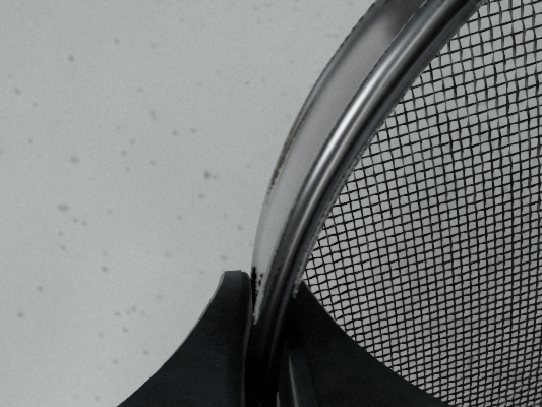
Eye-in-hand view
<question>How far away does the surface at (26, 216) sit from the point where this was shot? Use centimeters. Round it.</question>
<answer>About 28 centimetres.</answer>
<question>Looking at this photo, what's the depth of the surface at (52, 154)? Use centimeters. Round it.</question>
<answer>Depth: 29 centimetres.</answer>
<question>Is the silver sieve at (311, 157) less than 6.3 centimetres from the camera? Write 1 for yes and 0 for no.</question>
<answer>0</answer>
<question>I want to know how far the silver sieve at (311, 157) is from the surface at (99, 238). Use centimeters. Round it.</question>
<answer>Estimated: 21 centimetres.</answer>
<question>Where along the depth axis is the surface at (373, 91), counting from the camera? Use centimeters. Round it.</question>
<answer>Its depth is about 7 centimetres.</answer>
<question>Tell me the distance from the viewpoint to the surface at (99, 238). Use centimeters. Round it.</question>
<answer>The surface at (99, 238) sits about 27 centimetres away.</answer>
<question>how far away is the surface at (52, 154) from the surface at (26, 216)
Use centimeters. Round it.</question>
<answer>They're about 4 centimetres apart.</answer>
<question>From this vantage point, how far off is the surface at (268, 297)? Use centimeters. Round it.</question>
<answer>Roughly 8 centimetres from the viewpoint.</answer>
